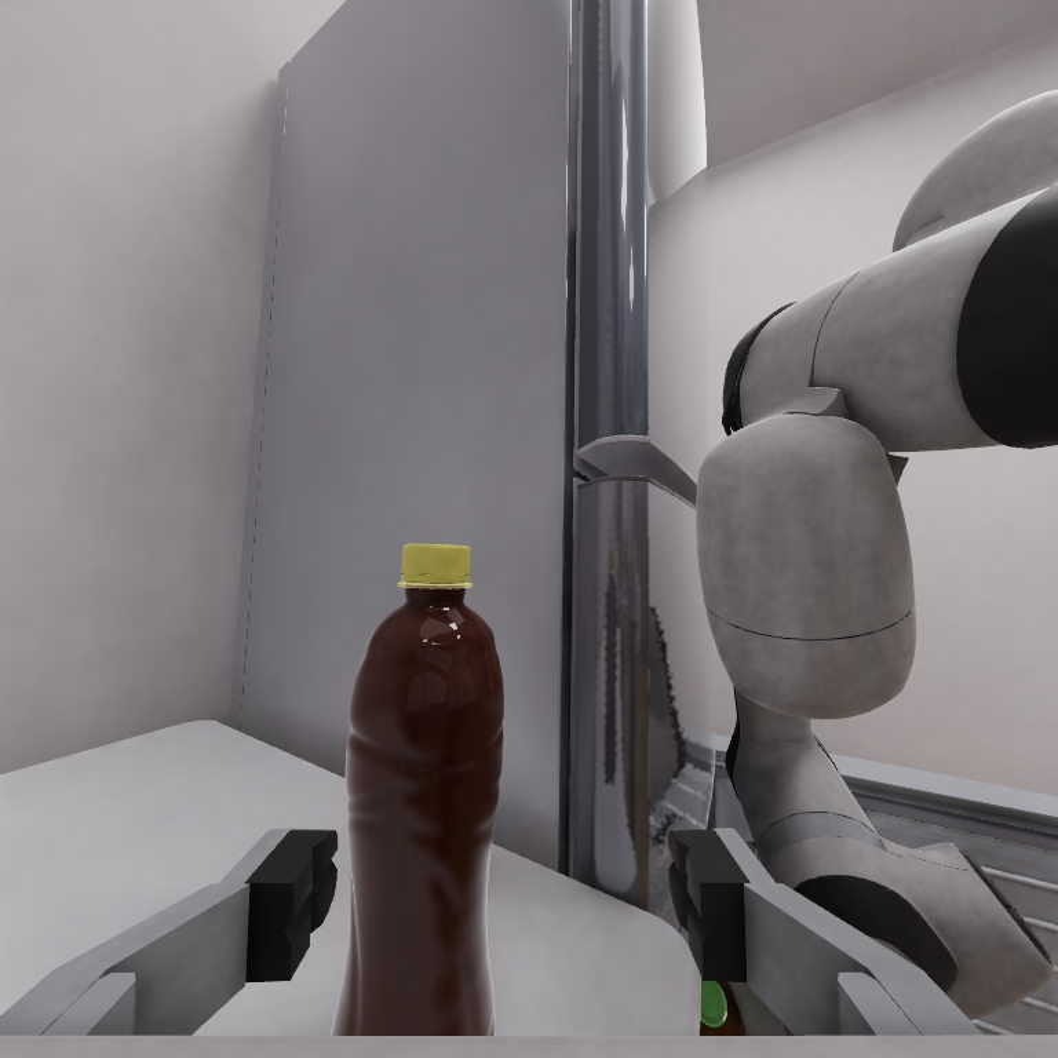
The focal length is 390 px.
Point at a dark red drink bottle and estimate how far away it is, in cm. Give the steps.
Position in the image: (401, 748)
Edge pixels: (346, 807), (495, 811)
Size in pixels = sqrt((495 - 346)^2 + (811 - 807)^2) = 149 px
Actual size ≈ 5.7 cm
Distance = focal length * actual size / size in pixels = 390 * 5.7 / 149 = 14.9 cm
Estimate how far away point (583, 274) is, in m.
0.32
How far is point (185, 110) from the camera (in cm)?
51.8
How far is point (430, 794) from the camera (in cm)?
13.7
